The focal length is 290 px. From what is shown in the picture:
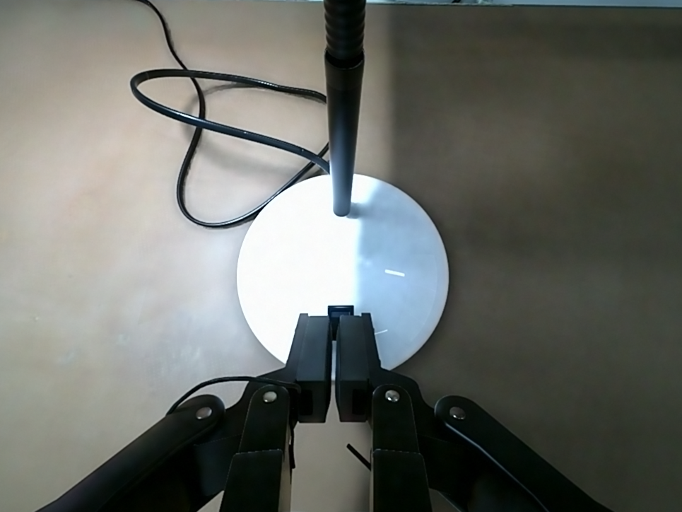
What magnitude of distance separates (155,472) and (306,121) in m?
0.236

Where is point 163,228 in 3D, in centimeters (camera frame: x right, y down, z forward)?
(-13.2, -2.1, 21.5)

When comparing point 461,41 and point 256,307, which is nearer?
point 256,307

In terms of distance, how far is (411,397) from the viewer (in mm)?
96

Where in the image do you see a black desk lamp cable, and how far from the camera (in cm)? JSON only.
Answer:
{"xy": [316, 159], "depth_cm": 18.5}

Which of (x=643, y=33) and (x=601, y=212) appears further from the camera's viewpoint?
(x=643, y=33)

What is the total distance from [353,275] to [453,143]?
0.481 feet

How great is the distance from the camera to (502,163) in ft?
0.741

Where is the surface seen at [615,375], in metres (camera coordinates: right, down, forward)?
(0.171, 0.074, 0.184)

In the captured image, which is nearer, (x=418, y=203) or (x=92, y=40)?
(x=418, y=203)

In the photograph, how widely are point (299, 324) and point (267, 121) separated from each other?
18.2 centimetres

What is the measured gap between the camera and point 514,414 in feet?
0.586

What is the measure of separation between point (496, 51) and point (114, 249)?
356 mm

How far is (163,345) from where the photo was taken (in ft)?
0.632

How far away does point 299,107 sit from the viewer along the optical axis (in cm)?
24.4

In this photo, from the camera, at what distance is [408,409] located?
0.087 meters

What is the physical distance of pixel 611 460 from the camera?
17.1 cm

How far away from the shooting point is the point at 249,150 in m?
0.233
